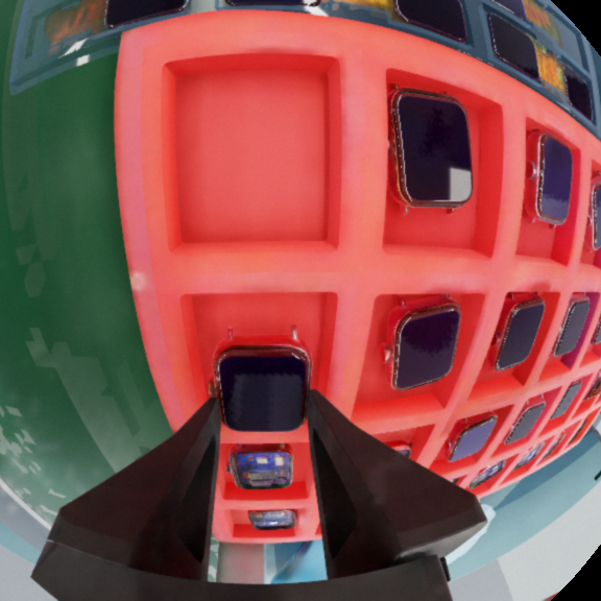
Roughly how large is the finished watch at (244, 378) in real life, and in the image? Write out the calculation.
True span ≈ 3.8 cm
Endpoints: (208, 378), (310, 378)
Span in pixels = 310 - 208 = 102 px
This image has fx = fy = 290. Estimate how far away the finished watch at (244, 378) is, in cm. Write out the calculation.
Depth = focal length · true span / span in pixels = 290 · 3.8 / 102 = 10.8 cm
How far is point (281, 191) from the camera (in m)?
0.10
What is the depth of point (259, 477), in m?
0.15
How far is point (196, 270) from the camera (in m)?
0.09
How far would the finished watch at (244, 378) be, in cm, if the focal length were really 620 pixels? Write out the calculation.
Depth = focal length · true span / span in pixels = 620 · 3.8 / 102 = 23.1 cm
